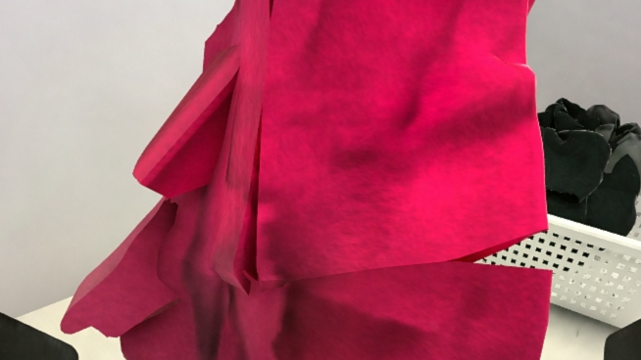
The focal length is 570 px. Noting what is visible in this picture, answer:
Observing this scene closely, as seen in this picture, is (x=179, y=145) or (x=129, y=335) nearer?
(x=179, y=145)

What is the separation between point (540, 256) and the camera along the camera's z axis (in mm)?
562

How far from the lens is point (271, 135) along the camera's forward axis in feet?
0.41

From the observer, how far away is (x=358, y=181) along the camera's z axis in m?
0.12

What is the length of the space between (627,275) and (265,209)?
0.50 meters

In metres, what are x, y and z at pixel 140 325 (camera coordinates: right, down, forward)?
(-0.051, 0.041, 0.164)

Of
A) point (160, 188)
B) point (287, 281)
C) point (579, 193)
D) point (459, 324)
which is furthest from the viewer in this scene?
point (579, 193)

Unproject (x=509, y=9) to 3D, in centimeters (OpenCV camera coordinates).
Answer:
(4.0, -3.6, 11.9)

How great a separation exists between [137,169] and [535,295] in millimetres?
100

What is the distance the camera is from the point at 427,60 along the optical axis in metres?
0.12

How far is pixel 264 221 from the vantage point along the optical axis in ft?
0.42

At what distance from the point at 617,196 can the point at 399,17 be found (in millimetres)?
626

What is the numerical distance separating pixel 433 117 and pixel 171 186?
0.07 metres

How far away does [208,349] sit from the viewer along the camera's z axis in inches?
6.30

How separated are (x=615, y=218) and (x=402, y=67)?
24.07 inches

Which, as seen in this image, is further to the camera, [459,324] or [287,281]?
[287,281]

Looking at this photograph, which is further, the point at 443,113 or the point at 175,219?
the point at 175,219

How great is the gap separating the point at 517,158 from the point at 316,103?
43 mm

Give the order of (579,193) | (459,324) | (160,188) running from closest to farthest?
(459,324) < (160,188) < (579,193)

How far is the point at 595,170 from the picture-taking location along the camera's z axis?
2.047ft

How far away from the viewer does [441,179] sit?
0.383 ft

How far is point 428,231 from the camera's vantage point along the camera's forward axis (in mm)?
117

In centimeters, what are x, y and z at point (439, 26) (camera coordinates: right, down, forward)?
(2.5, -3.2, 11.8)
